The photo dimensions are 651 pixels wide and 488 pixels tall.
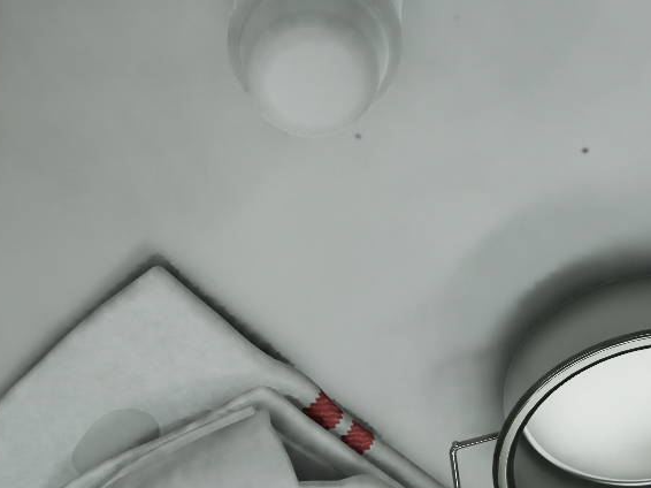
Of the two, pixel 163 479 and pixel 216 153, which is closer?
pixel 216 153

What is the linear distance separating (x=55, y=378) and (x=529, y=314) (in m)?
0.15

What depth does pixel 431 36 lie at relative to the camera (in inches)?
13.84

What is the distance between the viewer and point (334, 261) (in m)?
0.39

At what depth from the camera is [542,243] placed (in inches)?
15.17

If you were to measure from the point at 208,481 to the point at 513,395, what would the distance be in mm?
97

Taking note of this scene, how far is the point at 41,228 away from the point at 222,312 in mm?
60

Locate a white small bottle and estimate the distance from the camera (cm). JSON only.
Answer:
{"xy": [326, 75], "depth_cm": 28.2}

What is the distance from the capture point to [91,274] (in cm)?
39.7

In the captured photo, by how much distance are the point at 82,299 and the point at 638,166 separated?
0.557ft

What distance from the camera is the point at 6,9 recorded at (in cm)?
35.1

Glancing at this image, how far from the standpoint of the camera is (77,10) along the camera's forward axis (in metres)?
0.35

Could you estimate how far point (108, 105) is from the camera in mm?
365

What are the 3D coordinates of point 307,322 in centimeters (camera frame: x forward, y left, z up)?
(40.4, 0.5, -2.4)

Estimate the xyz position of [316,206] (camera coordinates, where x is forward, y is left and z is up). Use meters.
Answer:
(0.381, 0.003, 0.011)

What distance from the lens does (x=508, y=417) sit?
0.37 meters

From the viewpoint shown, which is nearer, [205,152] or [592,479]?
[205,152]

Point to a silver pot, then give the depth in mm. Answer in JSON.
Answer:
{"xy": [618, 470], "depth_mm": 430}

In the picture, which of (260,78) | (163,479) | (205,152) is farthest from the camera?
(163,479)
